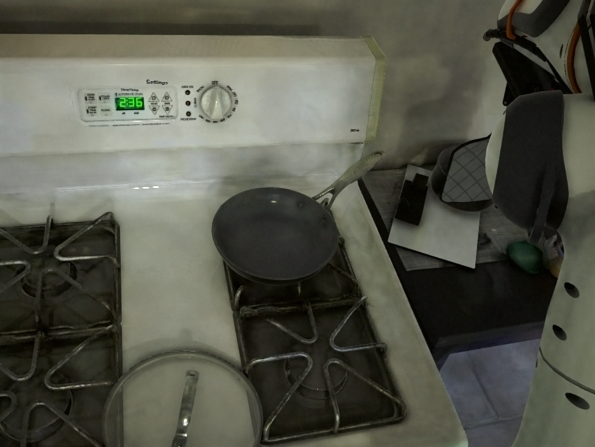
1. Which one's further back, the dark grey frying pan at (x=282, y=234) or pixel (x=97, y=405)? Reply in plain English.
Of the two, the dark grey frying pan at (x=282, y=234) and pixel (x=97, y=405), the farther is the dark grey frying pan at (x=282, y=234).
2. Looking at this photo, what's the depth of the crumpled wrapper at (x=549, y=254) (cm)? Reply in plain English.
The range from the camera to the crumpled wrapper at (x=549, y=254) is 125.8 cm.
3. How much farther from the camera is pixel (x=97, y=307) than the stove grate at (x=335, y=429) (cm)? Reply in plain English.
Depth-wise, pixel (x=97, y=307) exceeds the stove grate at (x=335, y=429) by 11.9 cm.
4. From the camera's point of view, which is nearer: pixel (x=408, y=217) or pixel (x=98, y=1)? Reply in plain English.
Looking at pixel (x=408, y=217) and pixel (x=98, y=1), the camera sits closer to pixel (x=98, y=1).
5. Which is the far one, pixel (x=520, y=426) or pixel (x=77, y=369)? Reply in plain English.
Between pixel (x=77, y=369) and pixel (x=520, y=426), the one that lies farther from the camera is pixel (x=77, y=369).
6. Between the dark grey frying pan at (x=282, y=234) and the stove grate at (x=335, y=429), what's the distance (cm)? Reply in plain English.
The dark grey frying pan at (x=282, y=234) and the stove grate at (x=335, y=429) sit about 33.9 cm from each other.
